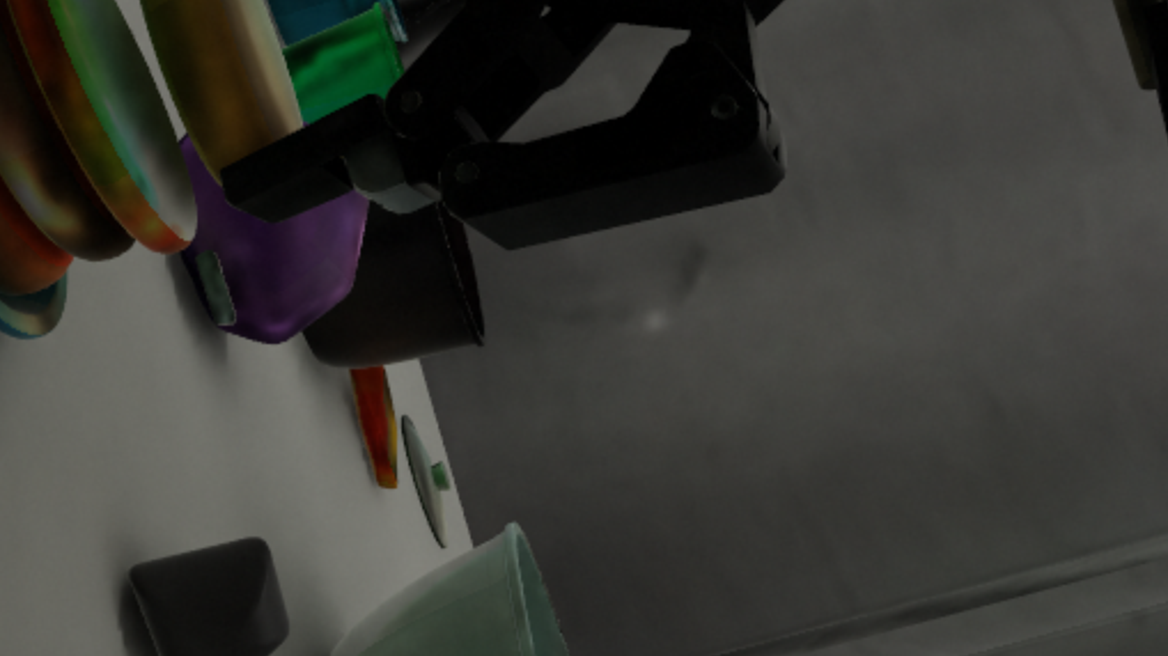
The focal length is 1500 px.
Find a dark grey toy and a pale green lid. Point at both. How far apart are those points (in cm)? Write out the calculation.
Dark grey toy: at (196, 613), depth ≈ 35.0 cm
Pale green lid: at (427, 494), depth ≈ 94.3 cm
Offset in the image plane ≈ 8.5 cm
Depth offset = 94.3 - 35.0 = 59.3 cm
Distance = √(offset in the image plane² + depth offset²) = √(8.5² + 59.3²) = 59.9 cm
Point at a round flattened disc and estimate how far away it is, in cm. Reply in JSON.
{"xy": [76, 28], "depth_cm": 27.2}
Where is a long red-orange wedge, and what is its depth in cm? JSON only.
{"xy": [382, 439], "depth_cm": 77.0}
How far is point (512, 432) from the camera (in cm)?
129.8
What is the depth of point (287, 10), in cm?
94.3
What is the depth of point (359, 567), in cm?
66.5
